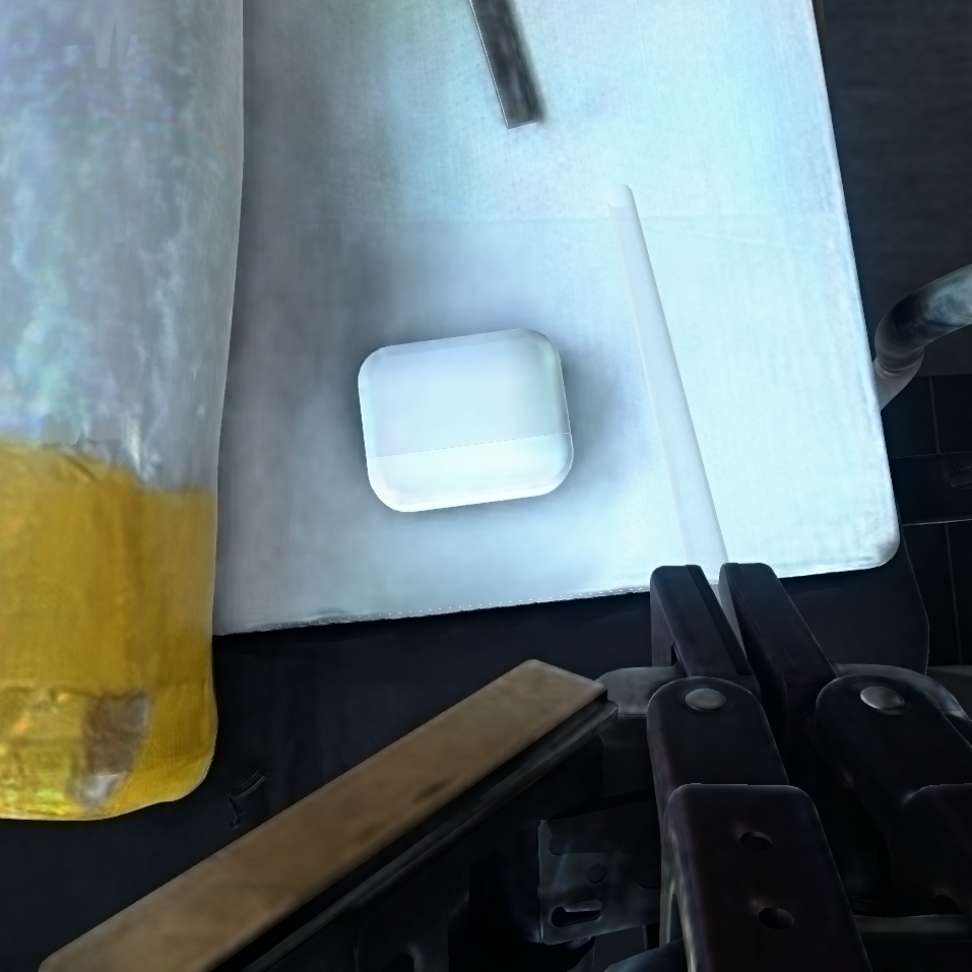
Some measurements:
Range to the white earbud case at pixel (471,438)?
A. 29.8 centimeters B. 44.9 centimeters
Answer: A. 29.8 centimeters
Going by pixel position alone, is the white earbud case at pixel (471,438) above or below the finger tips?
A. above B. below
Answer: A. above
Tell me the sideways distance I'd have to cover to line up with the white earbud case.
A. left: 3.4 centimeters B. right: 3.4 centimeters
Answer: A. left: 3.4 centimeters
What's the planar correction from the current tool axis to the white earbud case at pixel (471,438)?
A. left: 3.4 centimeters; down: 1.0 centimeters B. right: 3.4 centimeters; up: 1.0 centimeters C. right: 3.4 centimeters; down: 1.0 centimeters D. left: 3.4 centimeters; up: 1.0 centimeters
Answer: A. left: 3.4 centimeters; down: 1.0 centimeters
